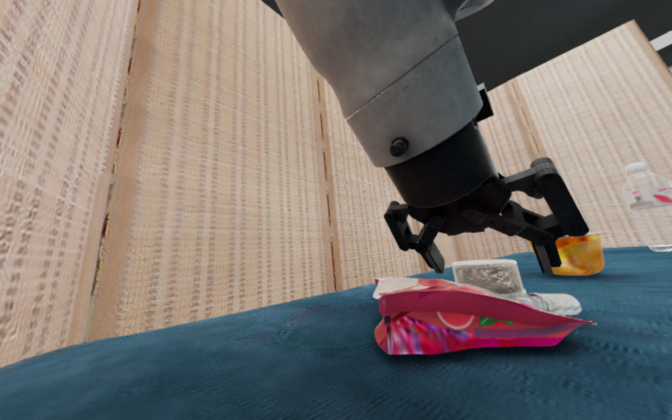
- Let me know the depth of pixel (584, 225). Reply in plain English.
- The range from the camera to pixel (584, 225) is 13.9 cm.
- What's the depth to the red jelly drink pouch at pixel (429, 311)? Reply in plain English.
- Along the camera's viewing axis, the red jelly drink pouch at pixel (429, 311) is 11.9 cm out.
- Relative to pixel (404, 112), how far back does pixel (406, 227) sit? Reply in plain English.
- The depth gap between pixel (404, 112) and the farther pixel (406, 227) is 12.2 cm.
